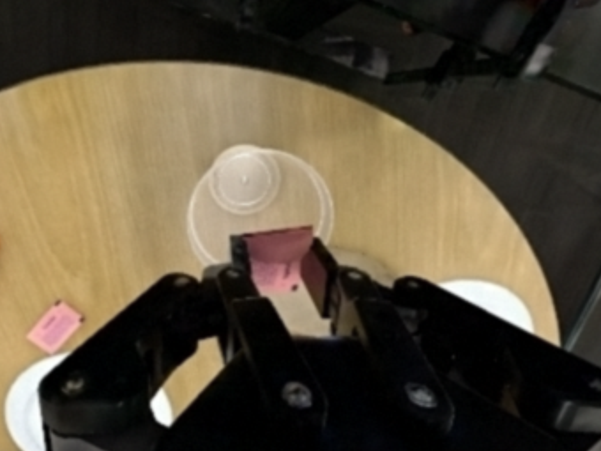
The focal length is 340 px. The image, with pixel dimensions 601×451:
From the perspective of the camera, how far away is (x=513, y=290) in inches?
17.32

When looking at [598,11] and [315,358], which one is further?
[598,11]

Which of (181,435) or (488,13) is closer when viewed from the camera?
(181,435)

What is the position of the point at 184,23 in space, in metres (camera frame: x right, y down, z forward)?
(-0.329, -0.552, 0.839)

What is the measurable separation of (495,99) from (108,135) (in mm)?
1187

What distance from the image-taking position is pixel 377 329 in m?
0.10

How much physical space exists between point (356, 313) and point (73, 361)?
0.249 feet

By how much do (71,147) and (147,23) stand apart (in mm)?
762

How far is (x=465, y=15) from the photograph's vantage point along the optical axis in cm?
29.7

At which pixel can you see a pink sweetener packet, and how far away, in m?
[46,338], 0.316 m

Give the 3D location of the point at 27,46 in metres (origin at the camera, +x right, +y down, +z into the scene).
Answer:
(-0.749, -0.487, 0.742)

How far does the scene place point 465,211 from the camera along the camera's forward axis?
0.39 m

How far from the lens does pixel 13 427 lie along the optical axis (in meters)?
0.34

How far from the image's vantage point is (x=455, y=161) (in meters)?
0.36

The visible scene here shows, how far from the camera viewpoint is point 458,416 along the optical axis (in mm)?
86

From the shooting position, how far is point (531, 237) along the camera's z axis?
1395 mm

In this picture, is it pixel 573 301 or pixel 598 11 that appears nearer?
pixel 598 11

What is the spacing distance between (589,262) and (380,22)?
1137mm
